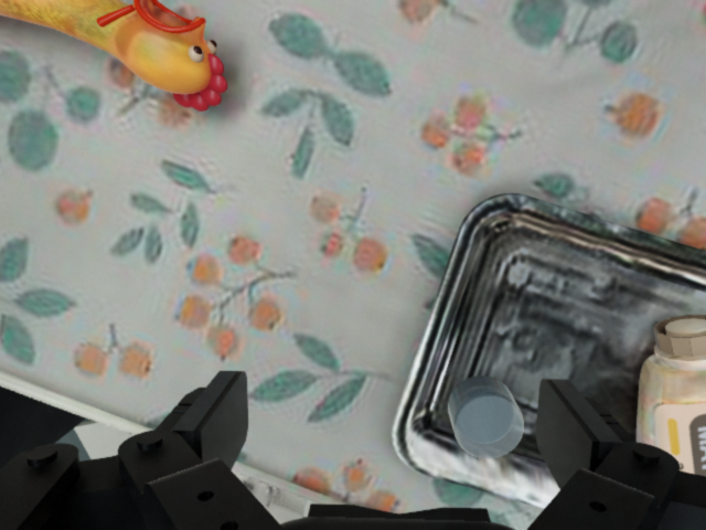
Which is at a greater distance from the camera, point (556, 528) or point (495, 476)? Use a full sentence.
Between point (556, 528) and point (495, 476), the greater distance from the camera belongs to point (495, 476).

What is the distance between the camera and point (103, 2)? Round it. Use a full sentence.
From where the picture was taken, point (103, 2) is about 0.26 m away.

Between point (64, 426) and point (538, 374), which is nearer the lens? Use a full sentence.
Comparing point (538, 374) and point (64, 426), the smaller distance from the camera belongs to point (538, 374).

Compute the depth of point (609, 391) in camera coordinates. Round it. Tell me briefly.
The distance from the camera to point (609, 391) is 0.32 m.

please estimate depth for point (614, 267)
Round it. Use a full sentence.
The distance between the camera and point (614, 267) comes out to 0.31 m.

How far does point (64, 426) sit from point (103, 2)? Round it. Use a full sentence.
Measured in 3D, the distance from point (103, 2) to point (64, 426) is 0.47 m.

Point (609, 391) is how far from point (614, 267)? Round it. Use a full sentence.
The actual distance between point (614, 267) and point (609, 391) is close to 0.08 m.

